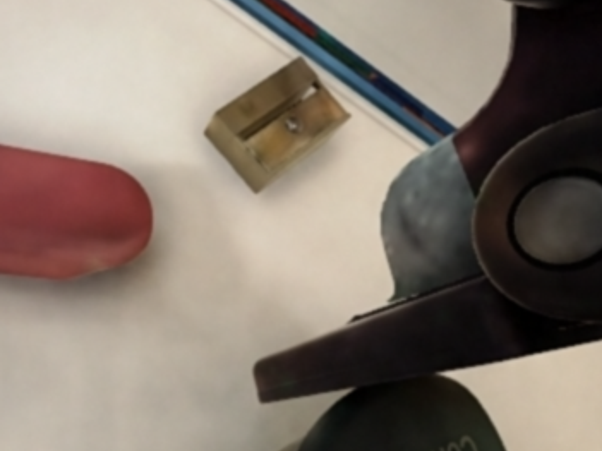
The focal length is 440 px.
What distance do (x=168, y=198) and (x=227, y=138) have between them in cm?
2.0

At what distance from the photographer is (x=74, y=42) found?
10.2 cm

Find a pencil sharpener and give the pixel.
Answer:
(259, 120)

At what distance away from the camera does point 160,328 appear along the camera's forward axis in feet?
0.267

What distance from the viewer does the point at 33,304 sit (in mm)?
69

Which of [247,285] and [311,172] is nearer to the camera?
[247,285]

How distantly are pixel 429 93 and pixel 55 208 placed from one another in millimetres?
118

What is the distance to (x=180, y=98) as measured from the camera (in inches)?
4.40

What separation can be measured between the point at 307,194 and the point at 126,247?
5.7 centimetres

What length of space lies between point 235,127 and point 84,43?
0.133 feet

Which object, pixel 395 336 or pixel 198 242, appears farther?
pixel 198 242

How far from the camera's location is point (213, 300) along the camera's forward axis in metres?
0.091

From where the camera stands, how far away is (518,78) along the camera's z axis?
0.136 ft

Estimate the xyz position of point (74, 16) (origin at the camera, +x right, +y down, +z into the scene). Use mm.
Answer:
(-55, -49, 105)

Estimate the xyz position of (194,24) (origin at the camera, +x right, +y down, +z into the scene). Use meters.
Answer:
(-0.031, -0.051, 0.126)

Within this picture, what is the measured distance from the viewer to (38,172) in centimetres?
7.1

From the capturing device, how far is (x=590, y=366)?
0.150m

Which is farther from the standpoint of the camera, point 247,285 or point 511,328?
point 247,285
